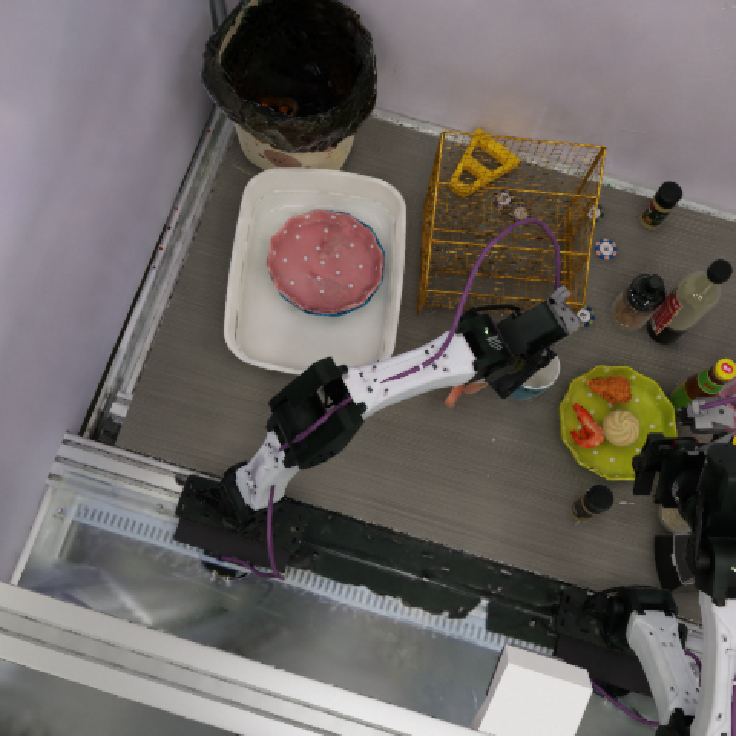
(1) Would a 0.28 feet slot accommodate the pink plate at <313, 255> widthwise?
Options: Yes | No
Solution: No
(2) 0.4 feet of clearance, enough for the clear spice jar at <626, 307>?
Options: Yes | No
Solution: Yes
